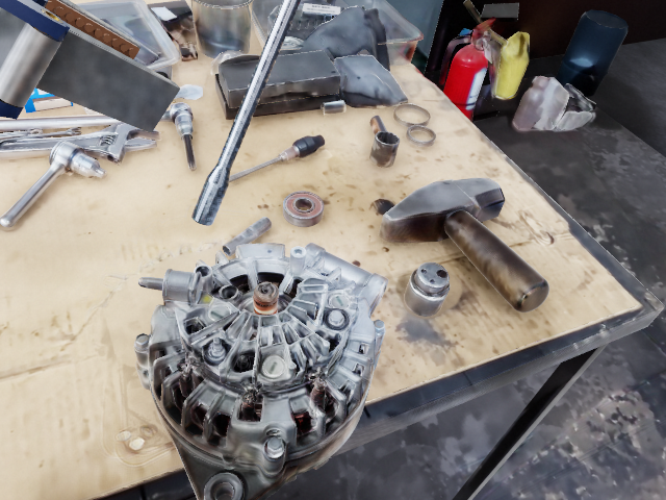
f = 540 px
How far is the grey alternator housing @ (305, 336) from where the picture was taken?
[1] 6.1 inches [2] 10.0 inches [3] 16.6 inches [4] 27.4 inches
-> [2]
Is the camera closer to the hammer @ (447, 200) than to point (262, 263)?
[1] No [2] Yes
-> [1]
The hammer @ (447, 200) and point (469, 349): distance?
[1] 10.1 inches [2] 31.0 inches [3] 5.7 inches [4] 17.7 inches
-> [3]
Depth-wise, which is further back, point (266, 338) or point (444, 248)?
[1] point (266, 338) [2] point (444, 248)
-> [2]
What is the true 3D distance from the grey alternator housing @ (305, 336) to point (444, 248)?
[1] 11.6 inches [2] 5.9 inches
-> [1]
